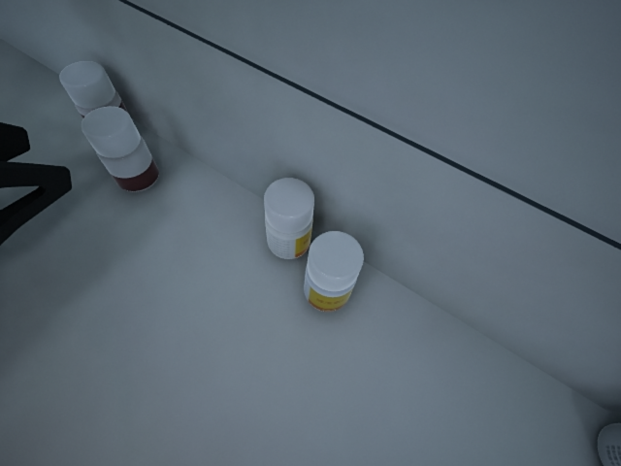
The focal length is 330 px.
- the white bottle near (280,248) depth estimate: 21.5 cm
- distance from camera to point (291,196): 19.1 cm
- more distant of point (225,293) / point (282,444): point (225,293)
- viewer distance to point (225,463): 17.1 cm
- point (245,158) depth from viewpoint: 22.3 cm
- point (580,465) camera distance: 18.0 cm
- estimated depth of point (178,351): 19.7 cm
